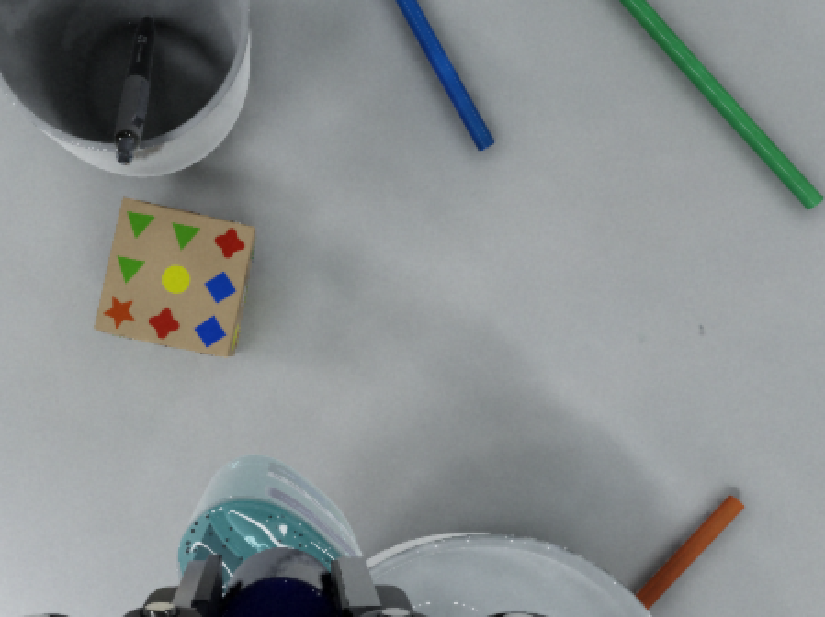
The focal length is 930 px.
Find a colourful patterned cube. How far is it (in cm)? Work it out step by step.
Position in the image: (155, 261)
Edge pixels: (108, 264), (246, 293)
Apparent span = √((246 − 108)² + (293 − 264)²) = 141 px
Physical span ≈ 5.4 cm
Depth = focal length × physical span / apparent span = 930 × 5.4 / 141 = 35.6 cm
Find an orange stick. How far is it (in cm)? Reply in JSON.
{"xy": [675, 566], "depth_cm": 41.5}
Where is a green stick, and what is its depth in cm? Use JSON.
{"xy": [721, 105], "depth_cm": 41.3}
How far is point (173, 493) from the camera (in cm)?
41.8
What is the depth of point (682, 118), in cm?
41.9
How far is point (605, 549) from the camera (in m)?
0.422
